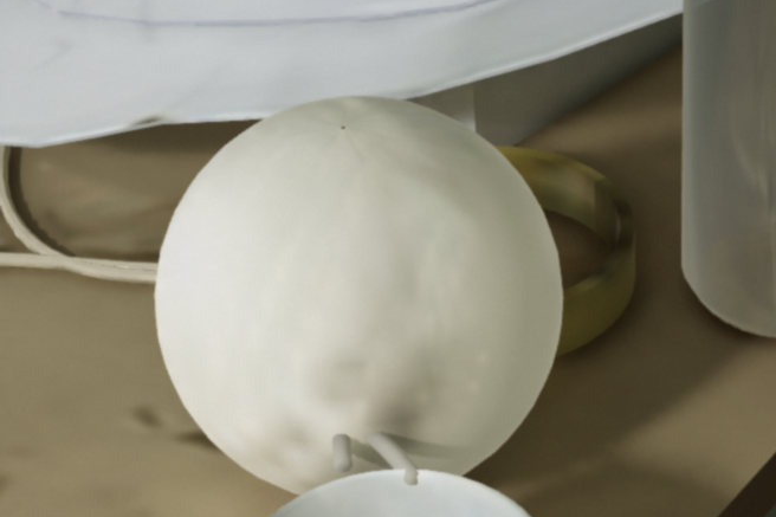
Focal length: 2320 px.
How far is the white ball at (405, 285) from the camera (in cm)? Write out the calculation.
Actual size ≈ 9.6 cm
Opposite edges: (156, 313), (560, 268)
Size in pixels = √((560 − 156)² + (313 − 268)²) = 406 px
Distance from the camera = focal length × actual size / size in pixels = 2320 × 9.6 / 406 = 54.9 cm
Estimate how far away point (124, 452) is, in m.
0.604
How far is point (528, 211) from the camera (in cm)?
54.9
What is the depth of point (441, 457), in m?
0.541
